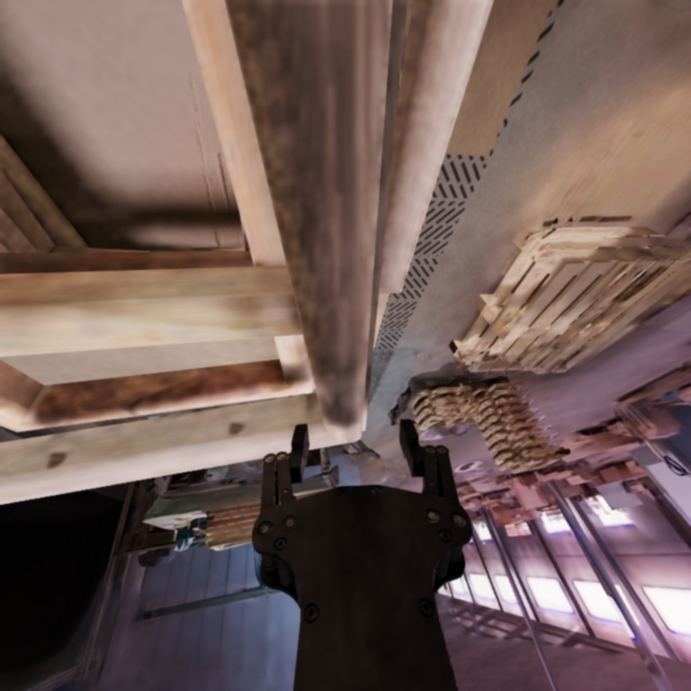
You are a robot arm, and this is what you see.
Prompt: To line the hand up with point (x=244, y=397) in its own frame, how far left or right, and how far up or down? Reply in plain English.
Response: The gripper should go 115 millimeters to the left and 35 millimeters down.

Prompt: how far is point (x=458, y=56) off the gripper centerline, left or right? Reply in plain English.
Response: Best guess: 53 millimeters to the right.

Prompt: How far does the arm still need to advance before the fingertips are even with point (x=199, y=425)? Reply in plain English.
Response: It's 25 millimeters.

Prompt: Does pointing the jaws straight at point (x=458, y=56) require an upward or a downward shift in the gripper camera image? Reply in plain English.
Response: Nudge it up.

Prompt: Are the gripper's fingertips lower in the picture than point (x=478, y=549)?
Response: No.

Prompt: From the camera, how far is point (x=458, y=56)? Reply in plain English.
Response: 131 millimeters, roughly.

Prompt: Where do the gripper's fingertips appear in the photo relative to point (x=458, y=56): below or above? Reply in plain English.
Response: In the photo, the gripper's fingertips are below point (x=458, y=56).

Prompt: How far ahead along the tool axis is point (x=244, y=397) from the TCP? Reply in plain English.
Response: 103 millimeters in the pointing direction.

